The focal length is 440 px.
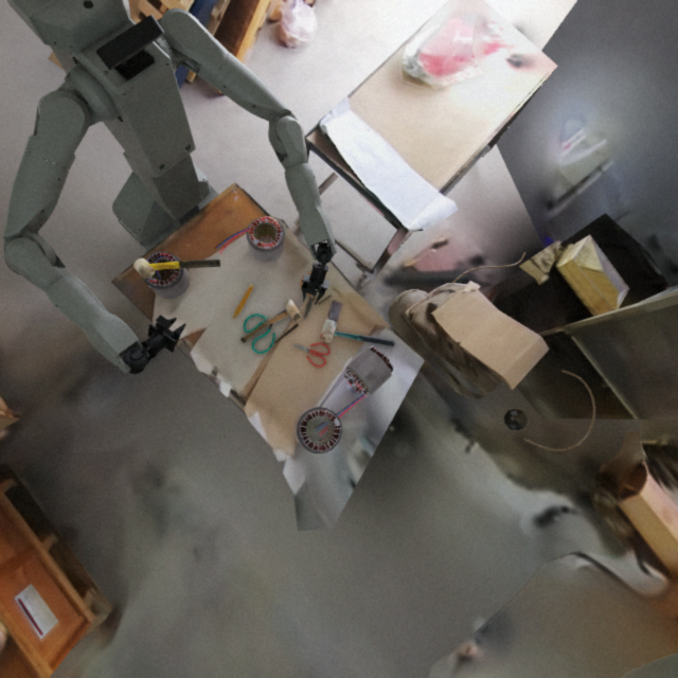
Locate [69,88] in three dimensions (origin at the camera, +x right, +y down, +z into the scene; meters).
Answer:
(-0.755, -0.702, 1.225)

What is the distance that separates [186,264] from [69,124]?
0.520 m

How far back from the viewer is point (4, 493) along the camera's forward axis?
81.38 inches

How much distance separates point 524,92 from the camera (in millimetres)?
2145

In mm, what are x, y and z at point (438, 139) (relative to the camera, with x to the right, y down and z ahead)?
(459, -924, 2025)

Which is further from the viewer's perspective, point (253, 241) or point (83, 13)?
point (253, 241)

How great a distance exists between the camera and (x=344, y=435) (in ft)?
5.613

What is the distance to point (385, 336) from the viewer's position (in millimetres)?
1809

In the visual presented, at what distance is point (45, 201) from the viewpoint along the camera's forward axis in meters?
1.272

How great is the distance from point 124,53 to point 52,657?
2.127 m

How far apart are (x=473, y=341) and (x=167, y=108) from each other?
4.884 feet

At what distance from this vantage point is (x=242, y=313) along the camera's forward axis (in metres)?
1.741

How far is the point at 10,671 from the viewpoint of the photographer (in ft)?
5.280

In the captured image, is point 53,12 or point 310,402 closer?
point 53,12

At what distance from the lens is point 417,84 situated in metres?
2.055

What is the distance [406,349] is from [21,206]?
1.377 metres

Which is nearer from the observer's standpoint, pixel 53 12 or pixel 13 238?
pixel 53 12

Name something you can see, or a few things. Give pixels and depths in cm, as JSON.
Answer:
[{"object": "yellow carton", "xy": [606, 288], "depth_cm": 196.8}, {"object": "tan-topped table", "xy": [410, 129], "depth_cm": 201.3}, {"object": "white sheet", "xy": [385, 186], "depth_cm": 192.8}, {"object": "brown cardboard sheet", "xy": [285, 384], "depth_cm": 171.3}, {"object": "tan slab", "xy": [482, 337], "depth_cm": 199.4}]
